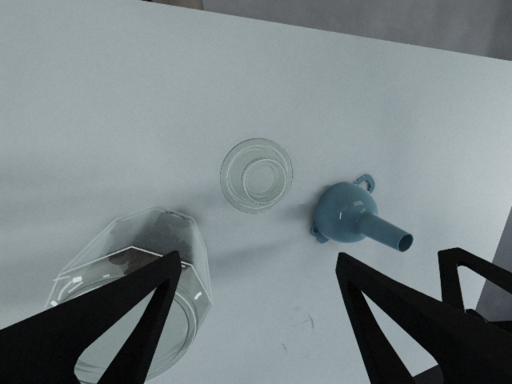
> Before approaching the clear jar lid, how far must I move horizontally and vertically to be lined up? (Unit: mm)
8 millimetres to the right; 16 millimetres up
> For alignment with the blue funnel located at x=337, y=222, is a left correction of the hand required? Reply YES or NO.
NO
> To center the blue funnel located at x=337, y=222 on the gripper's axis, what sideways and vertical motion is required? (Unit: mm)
112 millimetres to the right; 69 millimetres down
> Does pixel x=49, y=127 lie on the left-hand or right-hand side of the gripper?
Left
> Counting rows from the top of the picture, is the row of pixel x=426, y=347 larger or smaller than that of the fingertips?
Larger
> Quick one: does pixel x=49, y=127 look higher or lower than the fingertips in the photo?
Higher
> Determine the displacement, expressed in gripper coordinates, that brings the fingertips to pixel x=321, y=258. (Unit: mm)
110 millimetres to the right; 161 millimetres down; 185 millimetres forward
